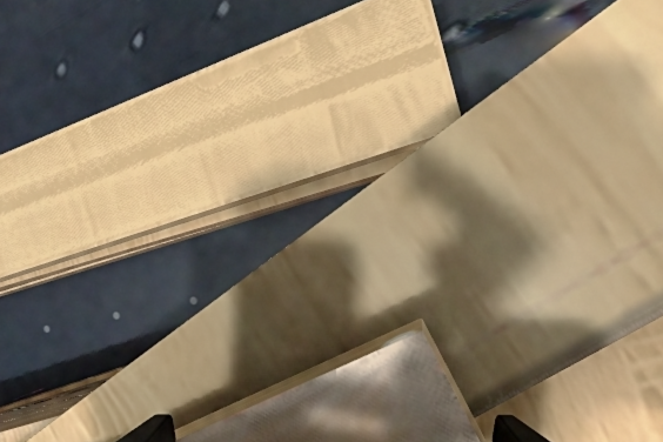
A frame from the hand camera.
**Question:** Quick one: depth of the undrilled light wood board seen at (183, 127)?
A: 0.242 m B: 0.519 m C: 0.113 m
**Answer:** A

**Question:** Quick one: depth of the stack board seen at (314, 191)?
A: 0.493 m B: 0.243 m
**Answer:** B

**Question:** Quick one: depth of pixel (657, 20)?
A: 0.397 m B: 0.057 m C: 0.109 m D: 0.208 m
**Answer:** C

**Question:** How do I reposition the tool tip sideways and up or down so it's aimed at the undrilled light wood board seen at (183, 127)?
A: left by 0.100 m, then up by 0.087 m B: right by 0.100 m, then down by 0.087 m C: right by 0.100 m, then up by 0.087 m D: left by 0.100 m, then down by 0.087 m
**Answer:** A

**Question:** How should I move, left or right, to get my gripper in line with the stack board seen at (314, 191)?
A: left B: right
**Answer:** A

**Question:** To center the gripper on pixel (657, 20), go left or right?
A: left B: right
**Answer:** B

**Question:** Should the gripper go up or down in the onboard camera view so it's aimed squarely at the stack board seen at (314, 191)?
A: down B: up
**Answer:** B

